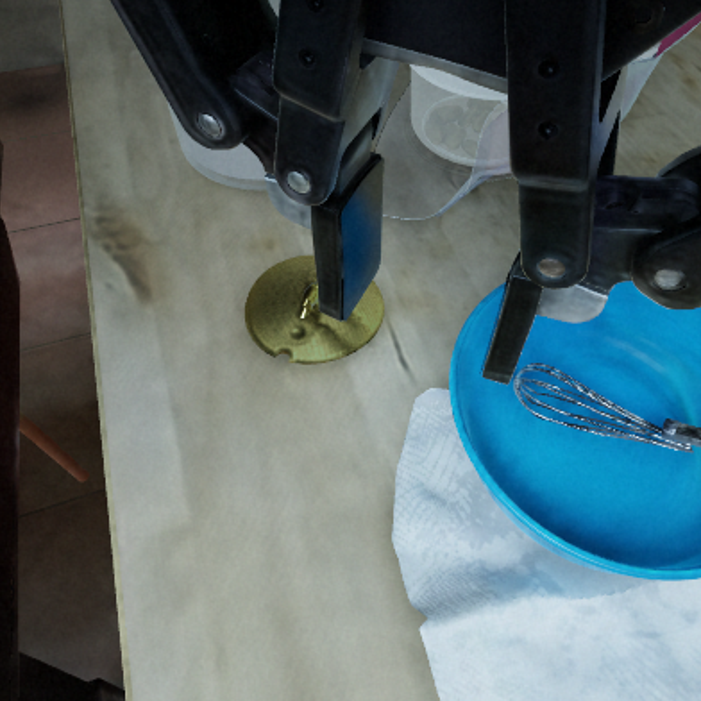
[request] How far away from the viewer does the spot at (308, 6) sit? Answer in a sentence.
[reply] The spot at (308, 6) is at a depth of 8.5cm.
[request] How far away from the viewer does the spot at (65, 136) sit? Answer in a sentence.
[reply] The spot at (65, 136) is at a depth of 176.4cm.
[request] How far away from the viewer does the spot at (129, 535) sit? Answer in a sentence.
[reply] The spot at (129, 535) is at a depth of 22.4cm.
